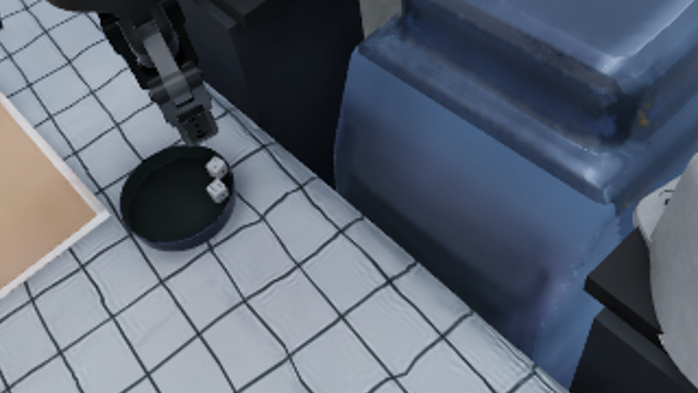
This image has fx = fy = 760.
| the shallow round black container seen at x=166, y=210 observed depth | 51.9cm. |
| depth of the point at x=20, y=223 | 52.2cm. |
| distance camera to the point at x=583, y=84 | 53.2cm. |
